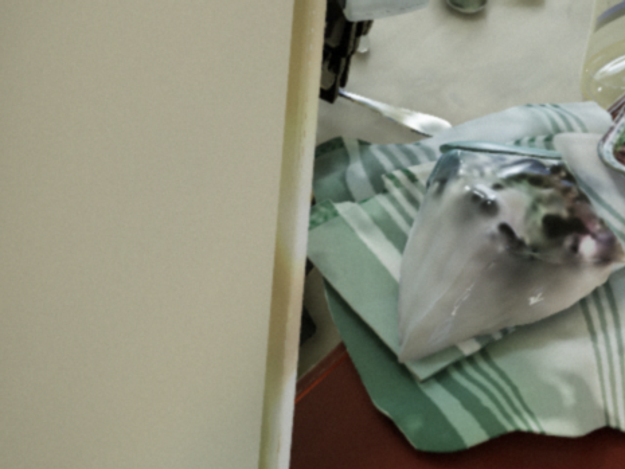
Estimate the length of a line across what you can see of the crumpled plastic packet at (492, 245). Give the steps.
Real span: about 13.6 cm
Opposite edges: (459, 141), (518, 325)
Apparent span = sqrt((518 - 459)^2 + (325 - 141)^2) = 193 px
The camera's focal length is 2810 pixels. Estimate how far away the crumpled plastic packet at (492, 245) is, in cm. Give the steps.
Distance from the camera = focal length * real span / apparent span = 2810 * 13.6 / 193 = 198.0 cm
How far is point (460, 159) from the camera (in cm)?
193.8
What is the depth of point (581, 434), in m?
1.851
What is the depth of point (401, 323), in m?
1.906
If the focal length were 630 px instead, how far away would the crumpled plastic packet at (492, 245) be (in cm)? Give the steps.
Distance from the camera = focal length * real span / apparent span = 630 * 13.6 / 193 = 44.4 cm
